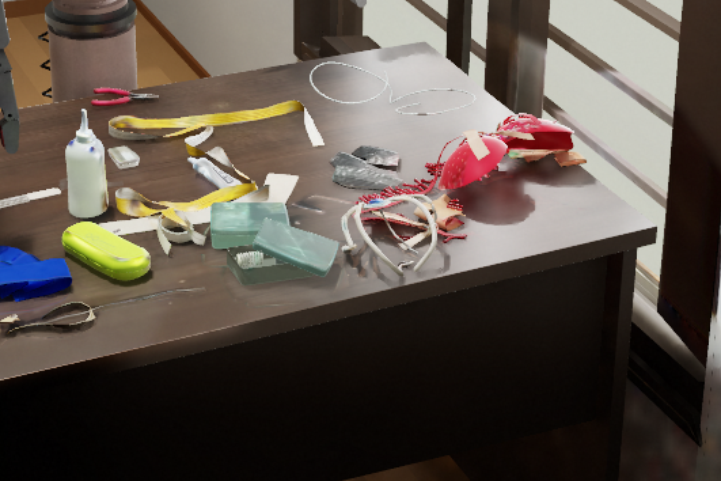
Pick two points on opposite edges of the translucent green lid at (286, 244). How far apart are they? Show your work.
Physical span: about 11.7 cm
Edge pixels: (256, 234), (333, 260)
Apparent span = sqrt((333 - 256)^2 + (260 - 234)^2) = 81 px
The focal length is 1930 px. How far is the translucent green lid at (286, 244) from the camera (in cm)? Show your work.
Distance = focal length * physical span / apparent span = 1930 * 11.7 / 81 = 278.8 cm
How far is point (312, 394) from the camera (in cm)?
289.1
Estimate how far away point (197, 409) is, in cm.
282.5
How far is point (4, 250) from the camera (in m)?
2.86
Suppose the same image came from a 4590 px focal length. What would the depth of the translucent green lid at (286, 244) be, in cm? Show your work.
Distance = focal length * physical span / apparent span = 4590 * 11.7 / 81 = 663.0 cm
